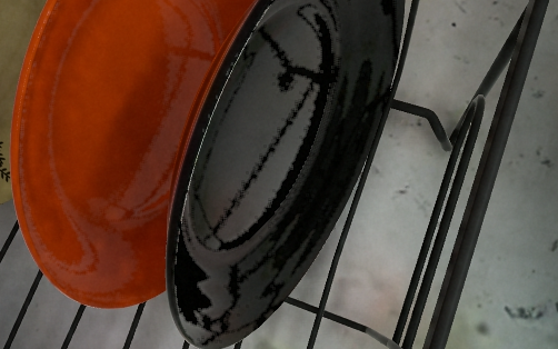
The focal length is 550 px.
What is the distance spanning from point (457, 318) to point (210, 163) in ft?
0.498

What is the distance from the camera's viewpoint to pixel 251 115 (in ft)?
0.580

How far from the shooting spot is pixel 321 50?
20.7 centimetres

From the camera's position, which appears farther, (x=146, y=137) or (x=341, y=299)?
(x=341, y=299)

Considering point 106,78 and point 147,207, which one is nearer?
point 106,78

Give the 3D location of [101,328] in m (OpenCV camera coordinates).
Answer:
(-0.090, 0.078, 0.274)

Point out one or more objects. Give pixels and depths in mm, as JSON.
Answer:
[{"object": "black plate", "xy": [312, 68], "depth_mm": 206}]

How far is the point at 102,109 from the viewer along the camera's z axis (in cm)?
18.1

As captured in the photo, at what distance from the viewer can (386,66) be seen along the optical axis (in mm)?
240

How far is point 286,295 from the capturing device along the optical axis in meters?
0.236

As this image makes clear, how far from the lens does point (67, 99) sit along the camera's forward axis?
6.58 inches

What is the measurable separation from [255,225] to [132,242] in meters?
0.050

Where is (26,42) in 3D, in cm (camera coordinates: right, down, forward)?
(-12.3, -6.4, 26.0)

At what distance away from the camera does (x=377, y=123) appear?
10.13 inches

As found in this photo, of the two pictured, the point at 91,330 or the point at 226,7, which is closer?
the point at 226,7

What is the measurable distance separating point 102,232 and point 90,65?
65mm

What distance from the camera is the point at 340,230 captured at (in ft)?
0.885

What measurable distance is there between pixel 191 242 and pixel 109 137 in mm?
48
